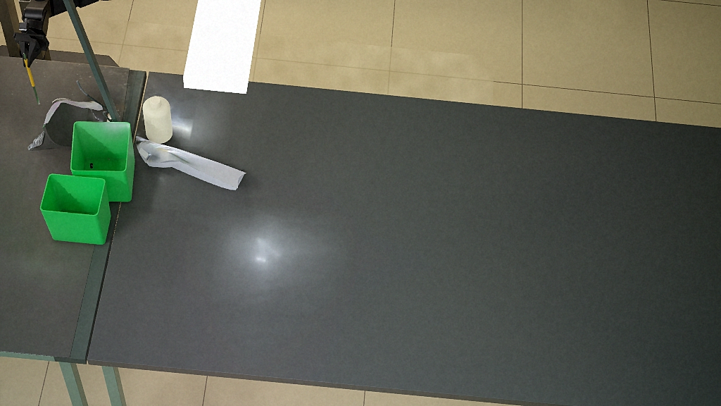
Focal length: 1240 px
What's the length of the vector from the green crate at column 68, row 213 to point column 9, row 96?
72 centimeters
At what distance from the camera does the green crate at column 68, row 213 appear?
402 centimeters
Estimate how far from the lens point column 59, row 170 is.
435 centimeters
What's the spatial distance between point column 90, row 70 and the white bottle at column 155, row 117?
45 centimeters
